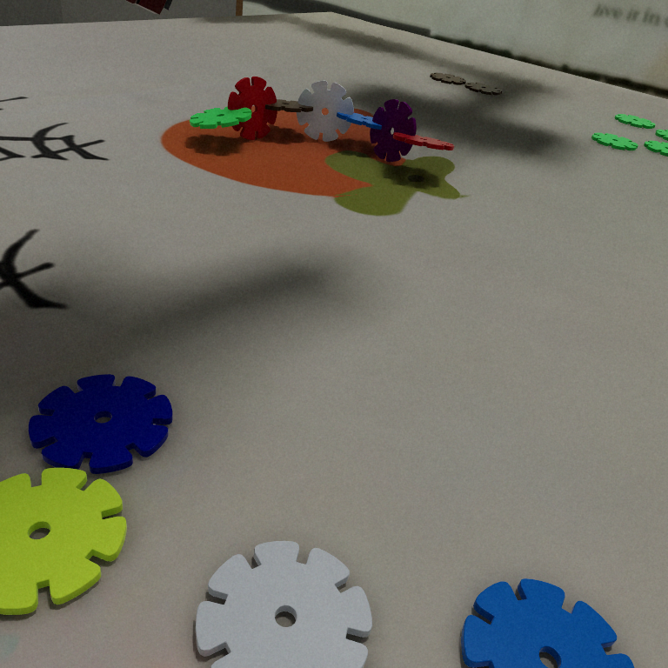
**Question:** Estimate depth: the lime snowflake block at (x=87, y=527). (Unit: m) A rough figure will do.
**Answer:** 0.12

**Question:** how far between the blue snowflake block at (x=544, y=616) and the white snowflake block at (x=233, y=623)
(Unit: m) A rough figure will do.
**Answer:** 0.06

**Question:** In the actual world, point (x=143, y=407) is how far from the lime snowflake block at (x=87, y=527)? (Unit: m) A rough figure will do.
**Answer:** 0.04

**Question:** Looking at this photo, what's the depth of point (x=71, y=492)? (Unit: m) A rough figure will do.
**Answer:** 0.13

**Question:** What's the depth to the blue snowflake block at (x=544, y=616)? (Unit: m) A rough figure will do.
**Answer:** 0.12

